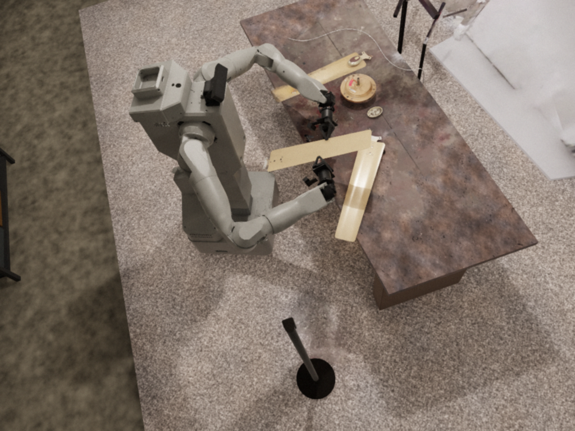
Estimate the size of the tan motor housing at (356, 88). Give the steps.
Actual size ≈ 19.6 cm
Edges: (340, 88), (376, 88)
Apparent size = 376 − 340 = 36 px
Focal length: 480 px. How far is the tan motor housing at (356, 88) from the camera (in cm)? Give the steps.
Distance = focal length × actual size / apparent size = 480 × 19.6 / 36 = 261.3 cm
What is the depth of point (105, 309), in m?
3.015
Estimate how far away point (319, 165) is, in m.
2.181
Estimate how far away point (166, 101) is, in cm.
193.5
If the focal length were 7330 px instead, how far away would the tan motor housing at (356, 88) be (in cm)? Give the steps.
Distance = focal length × actual size / apparent size = 7330 × 19.6 / 36 = 3990.8 cm
